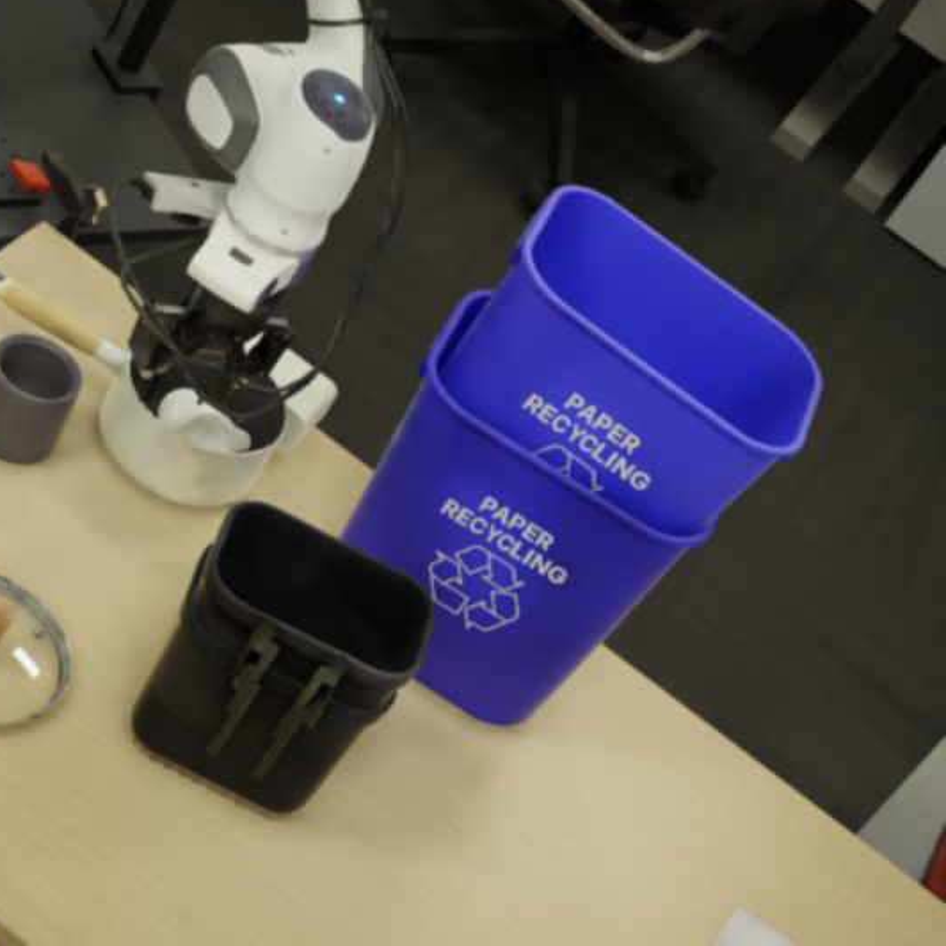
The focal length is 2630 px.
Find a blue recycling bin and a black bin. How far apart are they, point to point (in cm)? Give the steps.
Blue recycling bin: pixel (657, 376), depth ≈ 215.5 cm
Black bin: pixel (376, 616), depth ≈ 221.3 cm
Offset in the image plane ≈ 30.6 cm
Depth offset = 221.3 − 215.5 = 5.8 cm
Total distance = √(offset in the image plane² + depth offset²) = √(30.6² + 5.8²) = 31.1 cm
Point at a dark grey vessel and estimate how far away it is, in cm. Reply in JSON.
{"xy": [41, 397], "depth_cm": 243.7}
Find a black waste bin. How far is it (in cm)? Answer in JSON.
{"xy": [297, 760], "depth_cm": 216.8}
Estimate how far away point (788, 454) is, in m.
2.18
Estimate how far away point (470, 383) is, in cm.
224.1
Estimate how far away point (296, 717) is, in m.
2.11
